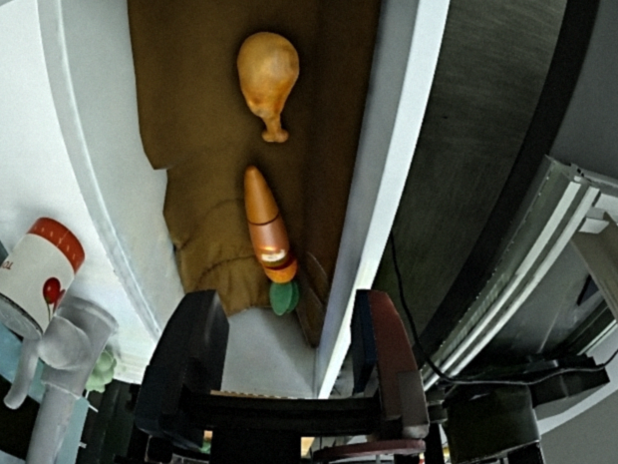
camera range to the brown chicken drumstick @ 257,67 (cm) ... 18.9
d_depth(point 549,39, the orange carrot @ 276,251) (cm) ... 19.5
distance from camera to the faucet @ 69,341 (cm) ... 15.1
lens-to-point 198,176 distance (cm) ... 26.0
point 203,210 depth (from camera) (cm) ... 28.2
